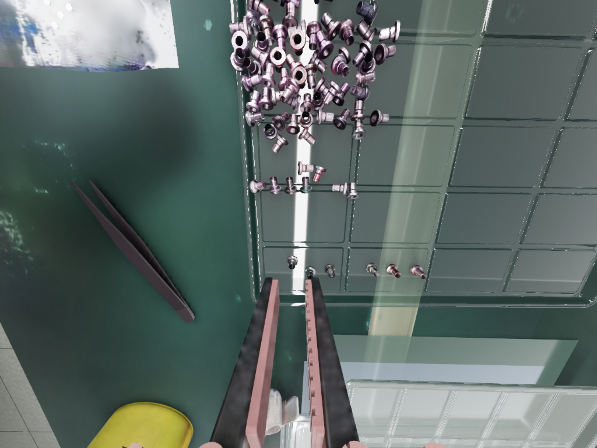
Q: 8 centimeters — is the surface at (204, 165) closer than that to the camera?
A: No
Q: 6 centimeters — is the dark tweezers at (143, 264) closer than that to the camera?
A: No
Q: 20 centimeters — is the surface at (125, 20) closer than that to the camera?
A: Yes
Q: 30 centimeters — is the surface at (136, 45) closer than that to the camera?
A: Yes
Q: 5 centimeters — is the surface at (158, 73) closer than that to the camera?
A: No
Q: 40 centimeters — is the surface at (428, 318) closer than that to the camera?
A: Yes
